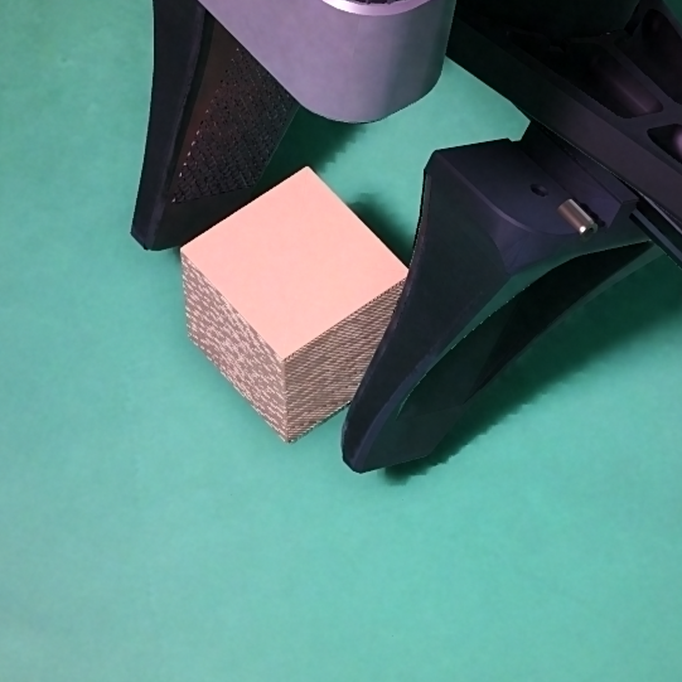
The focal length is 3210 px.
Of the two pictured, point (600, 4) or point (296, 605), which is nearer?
point (600, 4)

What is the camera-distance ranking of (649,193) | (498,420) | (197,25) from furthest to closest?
(498,420) > (197,25) > (649,193)

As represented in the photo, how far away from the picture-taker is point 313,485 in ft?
1.93

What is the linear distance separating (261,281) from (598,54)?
84 mm

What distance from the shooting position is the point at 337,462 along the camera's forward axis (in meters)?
0.59

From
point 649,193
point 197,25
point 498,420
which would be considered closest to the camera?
point 649,193

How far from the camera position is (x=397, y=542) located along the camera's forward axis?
1.904ft

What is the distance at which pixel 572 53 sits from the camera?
20.59 inches

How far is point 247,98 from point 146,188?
25 mm

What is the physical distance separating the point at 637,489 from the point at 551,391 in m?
0.03

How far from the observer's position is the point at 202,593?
0.57 meters

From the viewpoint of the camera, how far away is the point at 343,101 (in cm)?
45.3

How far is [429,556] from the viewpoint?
22.79 inches

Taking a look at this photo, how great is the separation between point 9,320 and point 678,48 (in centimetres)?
14.5

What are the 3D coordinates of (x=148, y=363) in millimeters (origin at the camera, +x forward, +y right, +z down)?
(602, -36, 4)

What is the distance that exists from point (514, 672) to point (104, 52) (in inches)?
6.25

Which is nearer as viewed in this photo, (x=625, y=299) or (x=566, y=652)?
(x=566, y=652)

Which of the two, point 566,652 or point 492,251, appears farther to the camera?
point 566,652

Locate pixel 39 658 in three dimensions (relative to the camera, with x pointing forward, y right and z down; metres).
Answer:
(0.568, -0.053, 0.056)

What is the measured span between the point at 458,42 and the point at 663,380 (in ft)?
0.36

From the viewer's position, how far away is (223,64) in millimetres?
566

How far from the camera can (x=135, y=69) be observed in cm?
63.9

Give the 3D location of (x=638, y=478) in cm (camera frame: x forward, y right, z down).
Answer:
(58.8, 5.4, 2.5)
